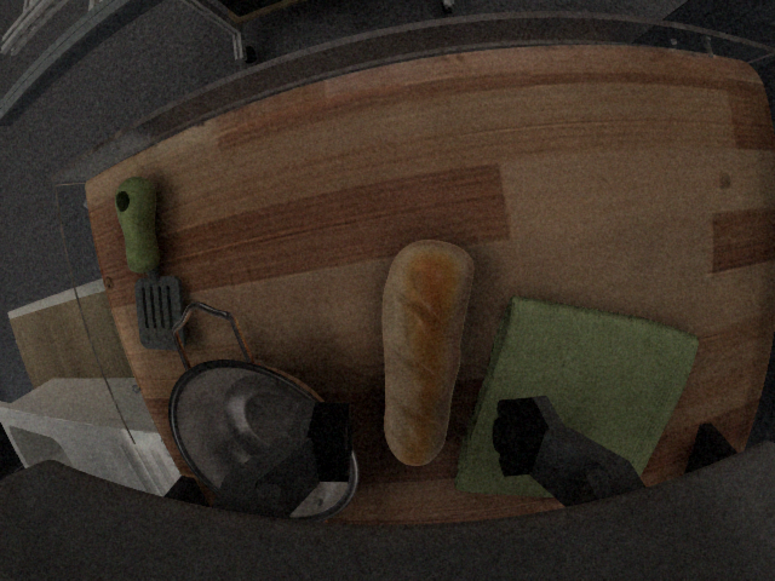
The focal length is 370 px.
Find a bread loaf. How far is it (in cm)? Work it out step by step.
Location: (437, 318)
Edge pixels: (384, 346), (459, 358)
Apparent size = √((459 − 384)² + (358 − 346)²) = 76 px
Real size ≈ 2.9 cm
Distance from the camera = focal length × real size ÷ apparent size = 370 × 2.9 ÷ 76 = 14.1 cm
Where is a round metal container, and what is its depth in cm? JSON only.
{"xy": [244, 395], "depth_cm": 17.5}
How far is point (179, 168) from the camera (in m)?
0.150
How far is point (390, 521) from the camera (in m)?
0.189
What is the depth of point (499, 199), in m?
0.138
